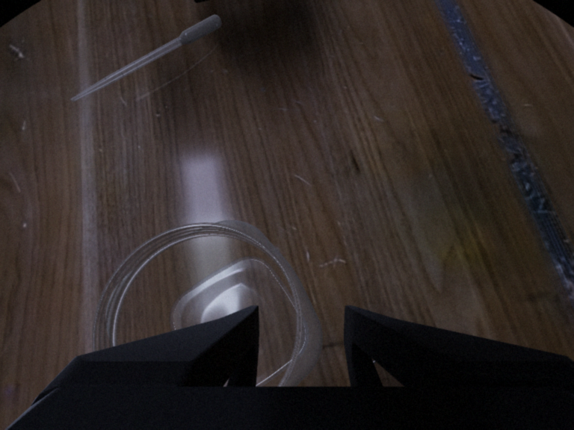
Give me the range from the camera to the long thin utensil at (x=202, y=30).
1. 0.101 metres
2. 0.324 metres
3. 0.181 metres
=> 2
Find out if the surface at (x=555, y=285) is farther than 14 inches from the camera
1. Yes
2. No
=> 2
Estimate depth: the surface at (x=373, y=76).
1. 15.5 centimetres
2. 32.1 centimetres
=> 2
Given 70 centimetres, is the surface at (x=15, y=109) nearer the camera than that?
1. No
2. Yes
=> 2
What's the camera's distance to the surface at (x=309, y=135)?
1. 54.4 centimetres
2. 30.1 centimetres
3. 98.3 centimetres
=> 2
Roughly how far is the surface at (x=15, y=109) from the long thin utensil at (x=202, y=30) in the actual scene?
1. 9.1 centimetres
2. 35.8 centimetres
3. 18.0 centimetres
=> 3
